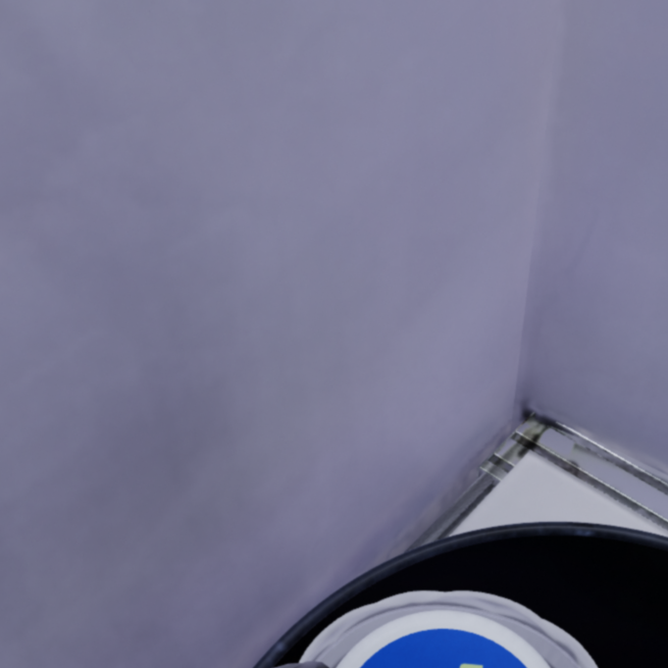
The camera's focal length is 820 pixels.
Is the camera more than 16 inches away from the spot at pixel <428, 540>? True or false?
True.
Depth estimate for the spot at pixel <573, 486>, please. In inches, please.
22.9 inches.
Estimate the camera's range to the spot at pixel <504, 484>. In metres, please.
0.588 metres.
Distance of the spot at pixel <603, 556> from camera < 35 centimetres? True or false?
True.
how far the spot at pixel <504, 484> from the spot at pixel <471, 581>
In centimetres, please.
32.1 centimetres.
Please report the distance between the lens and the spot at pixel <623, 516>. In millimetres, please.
558 millimetres.
